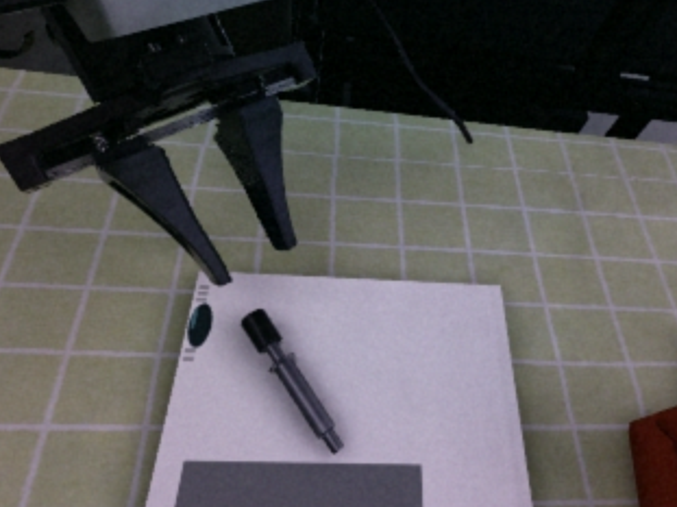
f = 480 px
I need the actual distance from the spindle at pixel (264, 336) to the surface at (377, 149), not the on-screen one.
Roughly 0.183 m.
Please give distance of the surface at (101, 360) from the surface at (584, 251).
0.321 m
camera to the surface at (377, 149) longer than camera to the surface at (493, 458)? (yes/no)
Yes
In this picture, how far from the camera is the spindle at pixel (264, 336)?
Around 0.254 m.
